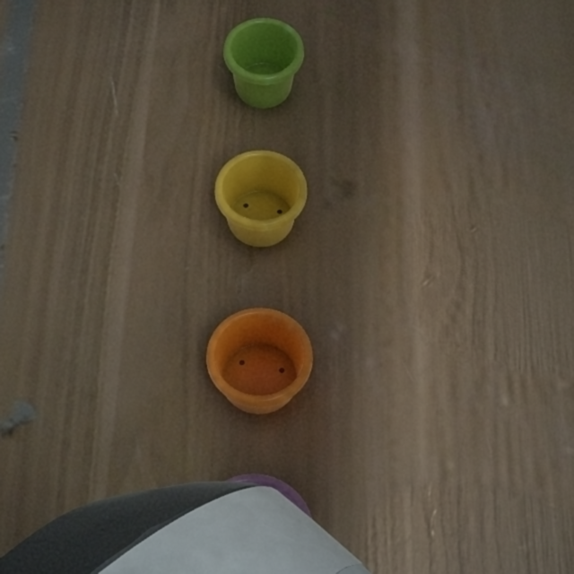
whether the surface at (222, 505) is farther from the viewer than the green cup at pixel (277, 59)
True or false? False.
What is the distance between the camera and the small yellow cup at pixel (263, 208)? 719 mm.
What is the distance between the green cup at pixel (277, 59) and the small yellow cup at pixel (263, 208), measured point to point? 108 mm.
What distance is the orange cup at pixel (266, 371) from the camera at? 668 mm.
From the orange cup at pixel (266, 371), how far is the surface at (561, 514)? 174 mm.
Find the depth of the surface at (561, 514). 637 mm.
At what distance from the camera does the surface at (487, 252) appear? 712 mm.
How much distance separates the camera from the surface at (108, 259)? 704 mm.
